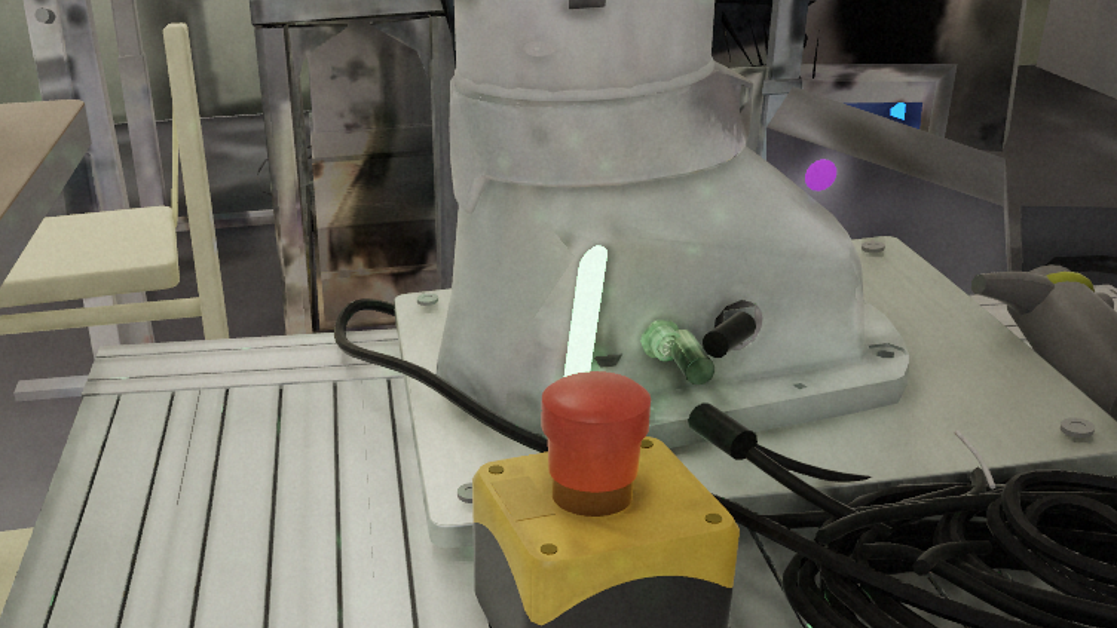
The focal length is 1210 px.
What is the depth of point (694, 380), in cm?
50.3
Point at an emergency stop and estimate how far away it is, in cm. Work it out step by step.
Pixel: (627, 558)
Edge pixels: (473, 555), (720, 504)
Size in pixels = √((720 − 473)² + (555 − 504)²) = 252 px
Actual size ≈ 9.4 cm
Depth = focal length × actual size / size in pixels = 1210 × 9.4 / 252 = 45.1 cm
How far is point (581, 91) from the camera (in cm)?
48.5
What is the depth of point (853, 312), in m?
0.55
